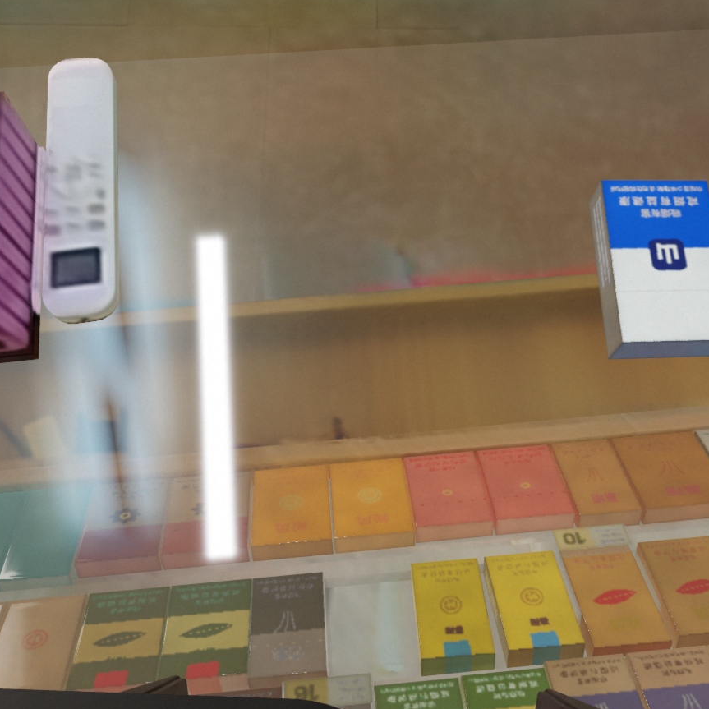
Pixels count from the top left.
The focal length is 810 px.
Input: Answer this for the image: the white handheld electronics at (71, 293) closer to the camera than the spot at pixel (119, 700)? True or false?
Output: False
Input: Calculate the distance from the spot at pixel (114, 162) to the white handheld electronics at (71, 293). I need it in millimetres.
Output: 77 mm
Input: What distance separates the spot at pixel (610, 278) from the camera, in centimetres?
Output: 37.6 cm
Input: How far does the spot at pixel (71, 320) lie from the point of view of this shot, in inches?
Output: 15.1 in
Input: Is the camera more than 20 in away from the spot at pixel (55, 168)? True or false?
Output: False
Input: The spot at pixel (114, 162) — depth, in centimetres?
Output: 41.0 cm
